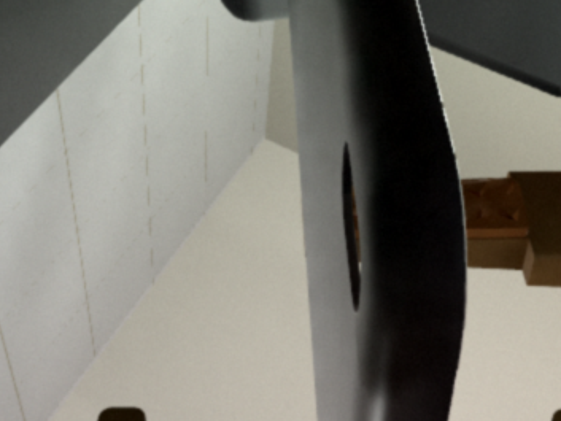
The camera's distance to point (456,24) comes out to 1.68 metres.
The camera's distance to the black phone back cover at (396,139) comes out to 0.08 metres.
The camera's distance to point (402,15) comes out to 0.09 metres.
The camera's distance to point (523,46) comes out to 1.65 metres.
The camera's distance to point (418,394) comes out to 0.08 metres.
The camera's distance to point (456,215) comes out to 0.08 metres.
